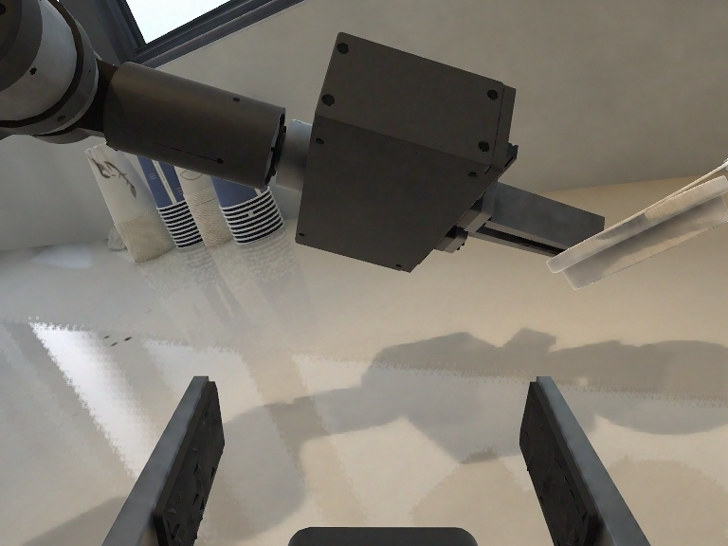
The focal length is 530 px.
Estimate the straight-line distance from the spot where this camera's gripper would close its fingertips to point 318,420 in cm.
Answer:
26.2

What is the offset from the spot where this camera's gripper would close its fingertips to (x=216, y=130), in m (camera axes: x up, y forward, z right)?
(0.112, 0.116, -0.077)

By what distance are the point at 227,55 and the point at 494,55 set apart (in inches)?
16.87

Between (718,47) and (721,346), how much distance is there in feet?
1.050

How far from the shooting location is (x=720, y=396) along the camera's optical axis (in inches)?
11.85

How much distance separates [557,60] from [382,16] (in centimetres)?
22.1

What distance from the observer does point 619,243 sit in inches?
9.40

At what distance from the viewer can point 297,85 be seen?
2.562 feet

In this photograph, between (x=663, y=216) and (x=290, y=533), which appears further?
(x=290, y=533)

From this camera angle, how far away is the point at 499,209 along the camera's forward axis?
11.58 inches

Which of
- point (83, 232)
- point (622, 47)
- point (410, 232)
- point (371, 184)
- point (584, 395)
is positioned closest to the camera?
point (371, 184)

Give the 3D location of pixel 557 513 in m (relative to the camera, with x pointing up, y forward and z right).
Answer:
(-0.056, 0.125, 0.045)

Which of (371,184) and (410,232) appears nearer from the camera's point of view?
(371,184)

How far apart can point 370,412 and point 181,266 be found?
1.987ft

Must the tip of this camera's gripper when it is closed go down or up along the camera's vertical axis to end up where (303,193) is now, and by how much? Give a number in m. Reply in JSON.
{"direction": "up", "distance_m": 0.083}

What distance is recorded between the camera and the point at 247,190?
0.852 m

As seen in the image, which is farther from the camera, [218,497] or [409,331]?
[409,331]

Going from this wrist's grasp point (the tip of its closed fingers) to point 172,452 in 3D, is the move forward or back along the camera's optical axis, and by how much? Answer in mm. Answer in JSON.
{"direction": "back", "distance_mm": 30}

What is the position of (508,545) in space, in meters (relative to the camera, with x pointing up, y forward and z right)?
(-0.135, 0.264, 0.071)

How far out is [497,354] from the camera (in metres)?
0.403

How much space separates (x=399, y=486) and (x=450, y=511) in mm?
38

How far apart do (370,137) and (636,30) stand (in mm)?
440

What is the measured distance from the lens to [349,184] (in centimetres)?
26.6

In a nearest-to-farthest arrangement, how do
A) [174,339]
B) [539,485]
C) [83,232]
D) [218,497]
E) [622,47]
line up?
[539,485]
[218,497]
[622,47]
[174,339]
[83,232]

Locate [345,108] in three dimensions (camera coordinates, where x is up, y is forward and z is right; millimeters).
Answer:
(68, 219, -8)

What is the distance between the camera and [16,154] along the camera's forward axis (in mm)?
1378

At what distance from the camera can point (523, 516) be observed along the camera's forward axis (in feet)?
0.904
